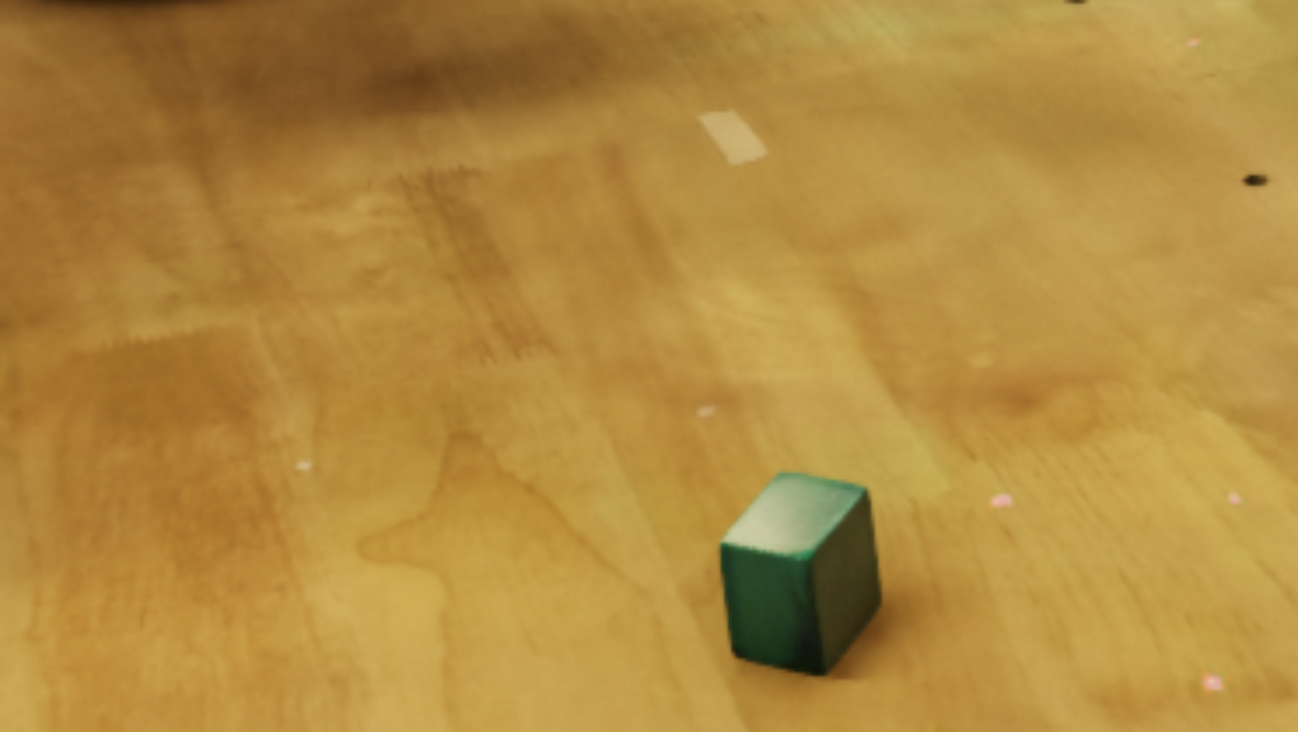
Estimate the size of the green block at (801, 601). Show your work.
True span ≈ 4.7 cm
Endpoints: (801, 472), (801, 672)
Apparent span = 672 - 472 = 200 px
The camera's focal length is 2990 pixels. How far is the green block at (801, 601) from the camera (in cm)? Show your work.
Depth = focal length · true span / apparent span = 2990 · 4.7 / 200 = 70.3 cm
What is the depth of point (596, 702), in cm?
68.7
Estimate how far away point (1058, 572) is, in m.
0.726
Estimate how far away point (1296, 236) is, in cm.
87.7
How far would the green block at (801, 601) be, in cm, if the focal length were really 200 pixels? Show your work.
Depth = focal length · true span / apparent span = 200 · 4.7 / 200 = 4.7 cm
